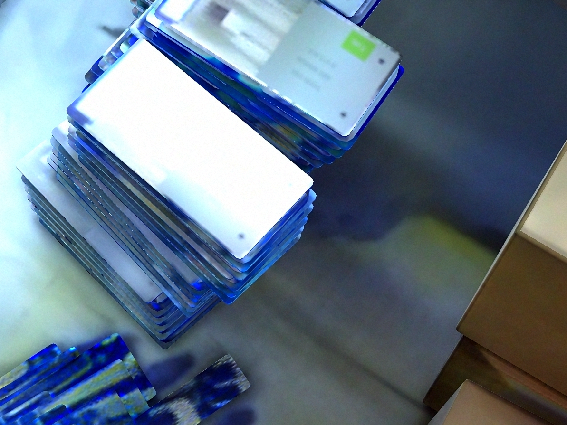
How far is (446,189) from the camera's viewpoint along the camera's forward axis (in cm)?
116.0

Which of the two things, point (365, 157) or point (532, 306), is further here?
point (365, 157)

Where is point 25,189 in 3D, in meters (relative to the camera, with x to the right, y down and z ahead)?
(-0.188, -0.017, 1.081)

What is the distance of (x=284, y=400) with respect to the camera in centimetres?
108.6

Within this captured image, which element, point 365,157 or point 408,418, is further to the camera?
point 365,157

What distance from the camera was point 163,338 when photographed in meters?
1.077

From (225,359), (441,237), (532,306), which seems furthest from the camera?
(441,237)

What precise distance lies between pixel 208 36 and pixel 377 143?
0.294 m

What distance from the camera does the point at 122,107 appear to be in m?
0.896

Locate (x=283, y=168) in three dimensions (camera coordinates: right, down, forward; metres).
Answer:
(0.000, -0.027, 0.889)

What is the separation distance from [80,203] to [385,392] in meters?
0.264

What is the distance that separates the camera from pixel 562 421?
965 mm

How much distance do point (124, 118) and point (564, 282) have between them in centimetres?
28.1

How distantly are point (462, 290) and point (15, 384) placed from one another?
342mm

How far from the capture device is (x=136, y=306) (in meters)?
1.068

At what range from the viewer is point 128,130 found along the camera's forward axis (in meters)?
0.891

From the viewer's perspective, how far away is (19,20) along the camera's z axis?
3.896 feet
